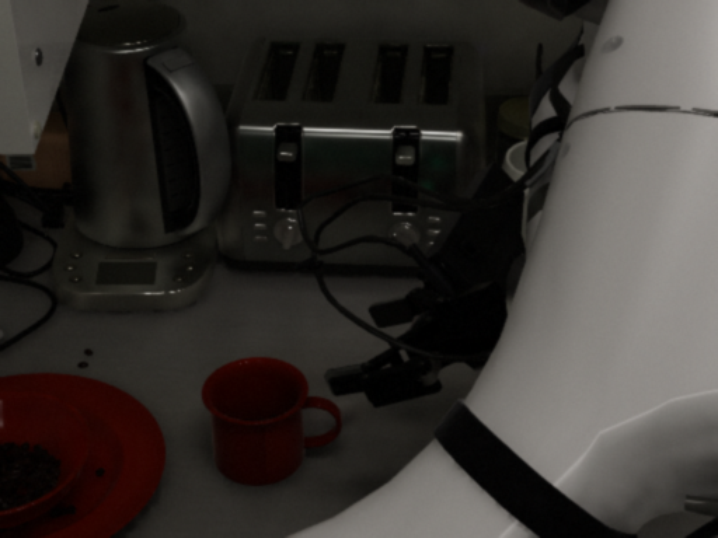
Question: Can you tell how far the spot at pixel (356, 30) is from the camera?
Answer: 160 centimetres

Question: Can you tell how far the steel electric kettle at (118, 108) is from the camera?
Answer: 141 centimetres

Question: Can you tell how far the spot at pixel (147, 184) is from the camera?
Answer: 145 centimetres

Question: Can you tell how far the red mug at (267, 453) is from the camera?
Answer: 120 centimetres

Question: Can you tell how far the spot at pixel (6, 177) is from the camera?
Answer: 163 centimetres

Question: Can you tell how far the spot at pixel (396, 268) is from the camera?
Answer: 147 centimetres

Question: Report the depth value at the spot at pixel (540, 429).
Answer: 40 centimetres

